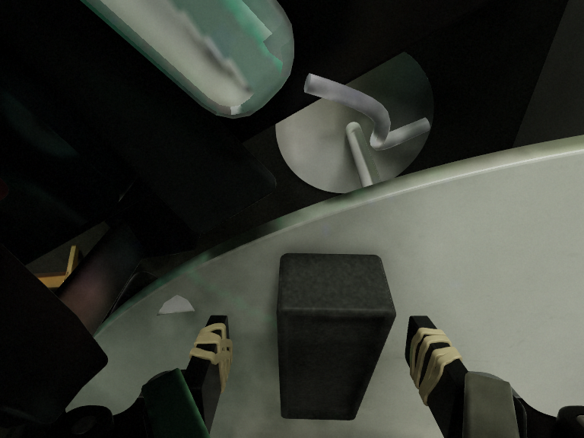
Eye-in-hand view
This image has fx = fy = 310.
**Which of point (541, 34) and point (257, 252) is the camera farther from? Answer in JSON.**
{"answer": "point (541, 34)"}

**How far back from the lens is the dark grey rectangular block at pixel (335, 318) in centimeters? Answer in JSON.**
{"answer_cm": 12.7}

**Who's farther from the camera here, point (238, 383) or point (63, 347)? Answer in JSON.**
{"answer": "point (238, 383)"}

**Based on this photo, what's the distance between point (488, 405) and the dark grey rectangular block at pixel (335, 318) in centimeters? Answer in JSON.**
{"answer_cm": 6.1}

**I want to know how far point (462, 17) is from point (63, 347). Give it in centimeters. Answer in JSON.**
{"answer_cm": 13.5}

